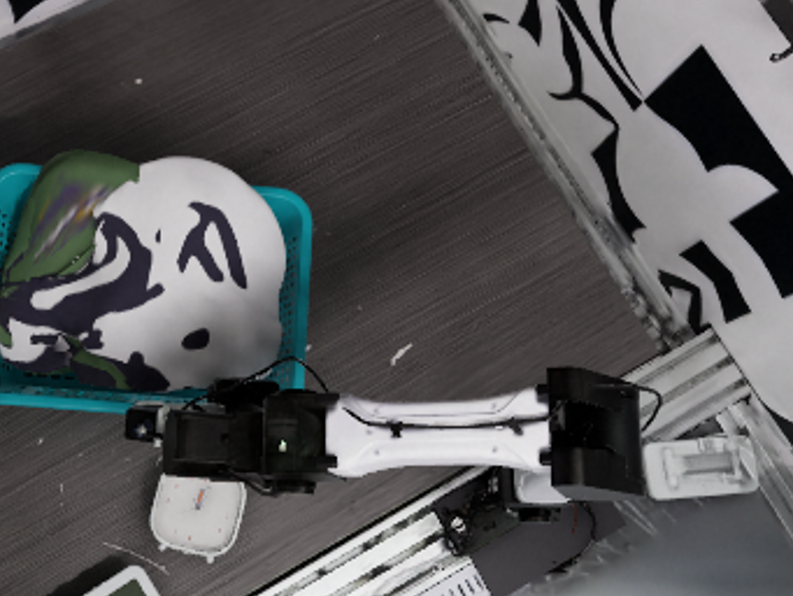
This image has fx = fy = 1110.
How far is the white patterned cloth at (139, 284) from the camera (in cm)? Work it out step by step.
Actual size ≈ 22.0 cm
Edge pixels: (139, 182), (139, 391)
Size in pixels = 391 − 182 = 209 px
Depth = focal length × actual size ÷ size in pixels = 1110 × 22.0 ÷ 209 = 116.8 cm
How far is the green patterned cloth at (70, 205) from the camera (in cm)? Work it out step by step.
Actual size ≈ 15.8 cm
Edge pixels: (25, 279), (102, 154)
Size in pixels = √((102 − 25)² + (279 − 154)²) = 147 px
Depth = focal length × actual size ÷ size in pixels = 1110 × 15.8 ÷ 147 = 119.3 cm
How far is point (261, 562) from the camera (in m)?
1.233
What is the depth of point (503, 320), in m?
1.334
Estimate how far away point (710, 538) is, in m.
1.291
